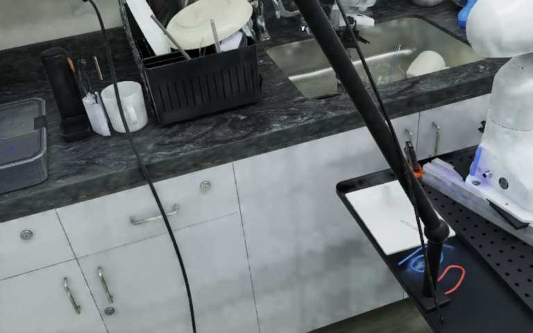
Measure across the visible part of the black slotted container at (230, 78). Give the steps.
Actual size ≈ 25.4 cm
Edges: (150, 92), (258, 68)
Size in pixels = √((258 − 150)² + (92 − 68)²) = 111 px
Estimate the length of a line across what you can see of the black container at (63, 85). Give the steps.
Actual size ≈ 16.8 cm
Edges: (50, 48), (74, 116)
Size in pixels = √((74 − 50)² + (116 − 48)²) = 72 px
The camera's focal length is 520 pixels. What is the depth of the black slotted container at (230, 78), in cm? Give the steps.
Depth = focal length × actual size / size in pixels = 520 × 25.4 / 111 = 119.0 cm
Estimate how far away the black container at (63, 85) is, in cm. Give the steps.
Depth = focal length × actual size / size in pixels = 520 × 16.8 / 72 = 121.3 cm
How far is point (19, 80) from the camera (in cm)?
152.6
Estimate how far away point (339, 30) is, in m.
1.46
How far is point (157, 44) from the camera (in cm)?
119.1
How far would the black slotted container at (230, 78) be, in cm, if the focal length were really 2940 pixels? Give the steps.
Depth = focal length × actual size / size in pixels = 2940 × 25.4 / 111 = 672.8 cm
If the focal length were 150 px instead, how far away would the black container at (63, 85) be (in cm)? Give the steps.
Depth = focal length × actual size / size in pixels = 150 × 16.8 / 72 = 35.0 cm
